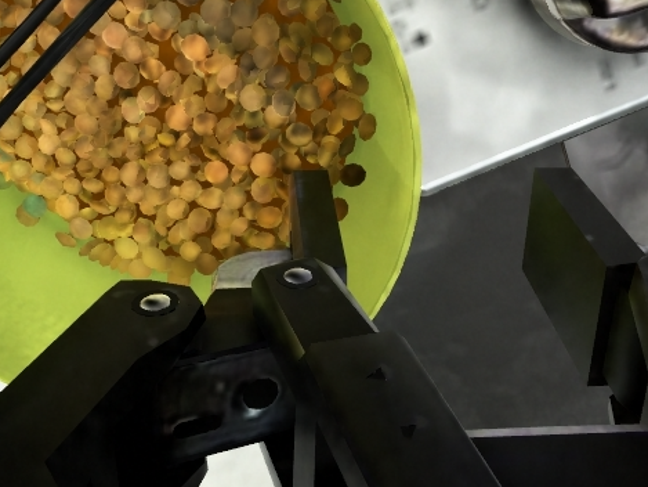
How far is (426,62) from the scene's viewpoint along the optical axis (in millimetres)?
238

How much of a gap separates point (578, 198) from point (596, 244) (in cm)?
1.6

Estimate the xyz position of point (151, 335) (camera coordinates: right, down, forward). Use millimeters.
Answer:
(-20, 11, 112)

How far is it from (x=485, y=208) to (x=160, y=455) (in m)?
0.232

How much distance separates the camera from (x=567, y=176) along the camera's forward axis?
16.4 cm

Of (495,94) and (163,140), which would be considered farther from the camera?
(495,94)

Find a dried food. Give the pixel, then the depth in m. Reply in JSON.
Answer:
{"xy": [155, 90], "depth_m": 0.212}

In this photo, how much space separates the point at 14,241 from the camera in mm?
229

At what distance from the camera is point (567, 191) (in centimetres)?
15.9

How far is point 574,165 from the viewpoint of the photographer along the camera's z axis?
121.9 centimetres

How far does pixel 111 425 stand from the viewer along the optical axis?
104mm

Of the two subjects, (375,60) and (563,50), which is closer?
(375,60)

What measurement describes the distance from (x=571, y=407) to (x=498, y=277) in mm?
64

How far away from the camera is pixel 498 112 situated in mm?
246

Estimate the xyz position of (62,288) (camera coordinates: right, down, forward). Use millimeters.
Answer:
(-63, 11, 230)

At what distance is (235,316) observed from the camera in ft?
0.412

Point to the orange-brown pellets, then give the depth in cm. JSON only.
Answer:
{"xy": [324, 105], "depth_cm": 21.5}
